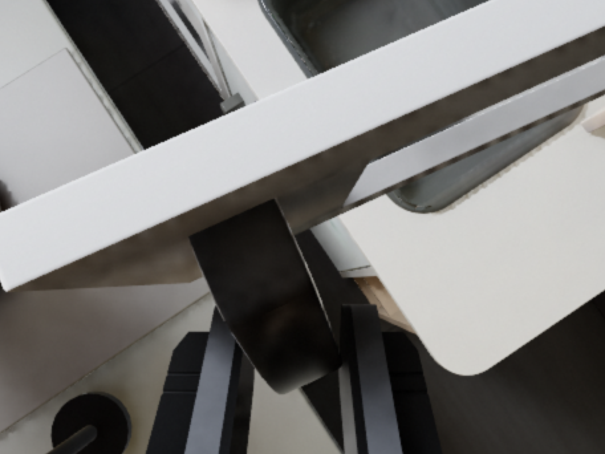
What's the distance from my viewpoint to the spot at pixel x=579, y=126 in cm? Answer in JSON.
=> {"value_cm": 46.8}
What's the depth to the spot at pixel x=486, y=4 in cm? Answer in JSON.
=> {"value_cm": 6.8}
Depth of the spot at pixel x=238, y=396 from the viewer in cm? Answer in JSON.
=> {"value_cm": 10.0}
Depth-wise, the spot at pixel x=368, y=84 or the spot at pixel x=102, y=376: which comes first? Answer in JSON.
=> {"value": "spot at pixel x=368, y=84"}
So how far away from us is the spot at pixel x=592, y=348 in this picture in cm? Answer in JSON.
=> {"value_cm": 100.3}
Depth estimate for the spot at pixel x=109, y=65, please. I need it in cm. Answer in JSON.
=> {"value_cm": 103.8}
